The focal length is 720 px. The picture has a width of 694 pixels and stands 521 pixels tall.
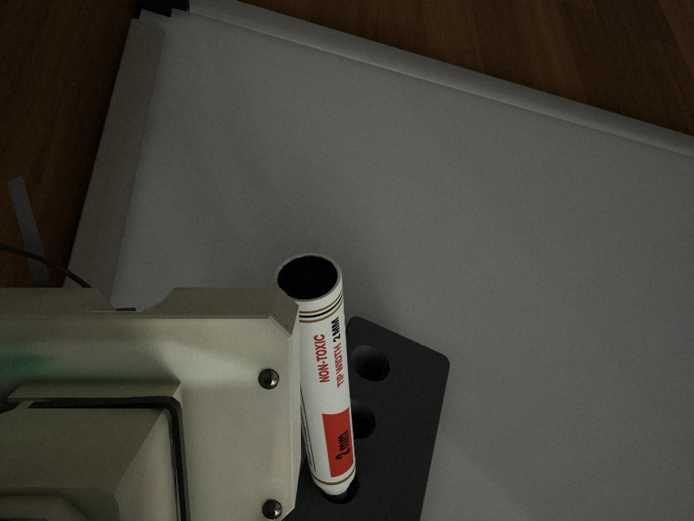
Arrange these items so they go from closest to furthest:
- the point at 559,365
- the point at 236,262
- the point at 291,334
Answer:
the point at 291,334 → the point at 236,262 → the point at 559,365

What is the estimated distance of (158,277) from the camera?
319mm

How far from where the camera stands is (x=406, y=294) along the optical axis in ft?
1.197

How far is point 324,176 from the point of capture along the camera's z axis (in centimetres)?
39.1

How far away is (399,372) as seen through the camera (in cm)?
29.5

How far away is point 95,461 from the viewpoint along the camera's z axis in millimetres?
109

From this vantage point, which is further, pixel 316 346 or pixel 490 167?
pixel 490 167

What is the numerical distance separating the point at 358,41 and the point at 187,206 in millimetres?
186

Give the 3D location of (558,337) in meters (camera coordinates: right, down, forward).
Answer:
(0.114, 0.041, 0.386)

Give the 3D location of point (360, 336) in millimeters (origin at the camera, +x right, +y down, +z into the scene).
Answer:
(5, 32, 298)

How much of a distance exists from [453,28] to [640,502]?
0.351 m

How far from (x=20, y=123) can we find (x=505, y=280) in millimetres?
262

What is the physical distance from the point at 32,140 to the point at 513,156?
0.284 meters

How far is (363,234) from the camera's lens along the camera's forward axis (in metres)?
0.377

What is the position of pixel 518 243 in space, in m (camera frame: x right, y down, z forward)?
(0.100, -0.010, 0.416)

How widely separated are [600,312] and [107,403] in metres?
0.337

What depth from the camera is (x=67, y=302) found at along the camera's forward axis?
0.487ft

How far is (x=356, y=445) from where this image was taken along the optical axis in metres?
0.270

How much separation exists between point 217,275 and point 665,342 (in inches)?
10.26

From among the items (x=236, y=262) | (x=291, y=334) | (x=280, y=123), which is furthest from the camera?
(x=280, y=123)

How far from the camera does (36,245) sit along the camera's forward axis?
0.538 ft
